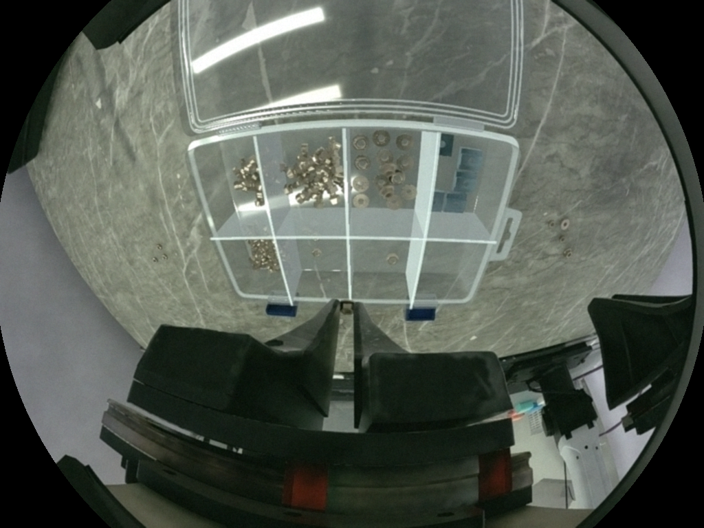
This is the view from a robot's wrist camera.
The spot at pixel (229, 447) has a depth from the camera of 28 cm.
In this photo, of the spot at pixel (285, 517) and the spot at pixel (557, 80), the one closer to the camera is the spot at pixel (285, 517).
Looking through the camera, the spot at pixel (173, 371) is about 3 cm away.
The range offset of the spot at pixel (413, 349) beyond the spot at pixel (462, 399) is 27 cm.
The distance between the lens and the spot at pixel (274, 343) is 7 cm.
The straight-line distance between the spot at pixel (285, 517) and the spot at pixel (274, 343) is 6 cm.
